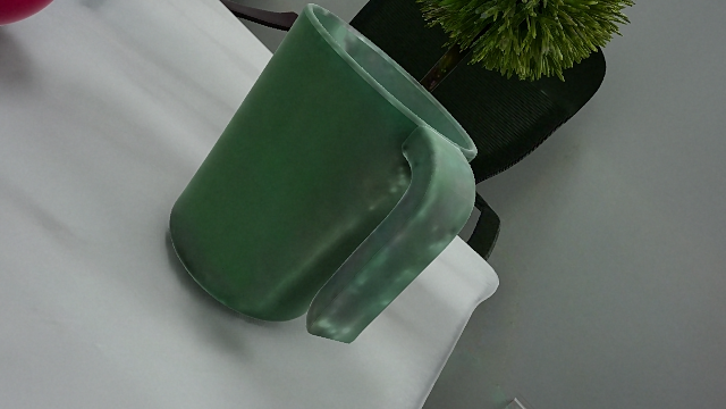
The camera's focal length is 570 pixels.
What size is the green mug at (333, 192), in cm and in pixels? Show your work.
Physical size ≈ 13.2 cm
Edges: (251, 317), (410, 76)
Size in the image = sqrt((410 - 251)^2 + (317 - 76)^2) = 289 px
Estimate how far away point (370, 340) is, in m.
0.293
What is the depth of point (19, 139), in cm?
22.5
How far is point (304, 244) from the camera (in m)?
0.214
